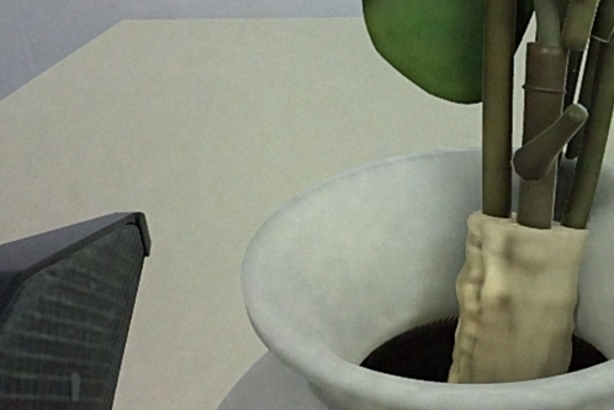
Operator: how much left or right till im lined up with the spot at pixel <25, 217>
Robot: Looks like 17.5cm left.
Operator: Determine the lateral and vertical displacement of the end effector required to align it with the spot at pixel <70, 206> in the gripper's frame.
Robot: Move 15.8cm left and 16.2cm down.
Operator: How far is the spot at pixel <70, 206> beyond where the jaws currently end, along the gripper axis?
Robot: Still 25.8cm.
